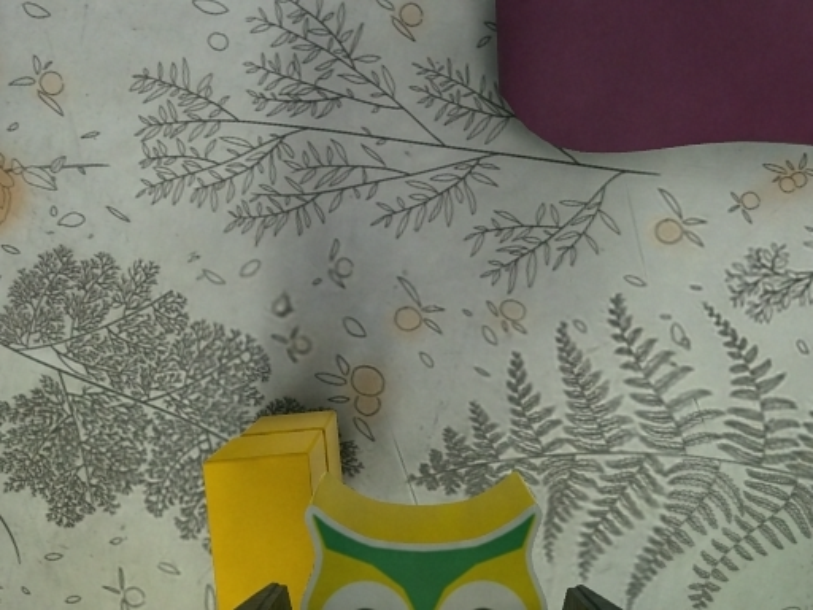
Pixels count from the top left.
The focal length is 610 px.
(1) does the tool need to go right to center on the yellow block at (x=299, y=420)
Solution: No
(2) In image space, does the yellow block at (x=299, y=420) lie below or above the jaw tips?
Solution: Above
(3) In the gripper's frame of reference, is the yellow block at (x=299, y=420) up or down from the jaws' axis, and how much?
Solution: 0.029m down
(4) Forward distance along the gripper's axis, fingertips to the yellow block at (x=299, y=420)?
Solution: About 0.073m
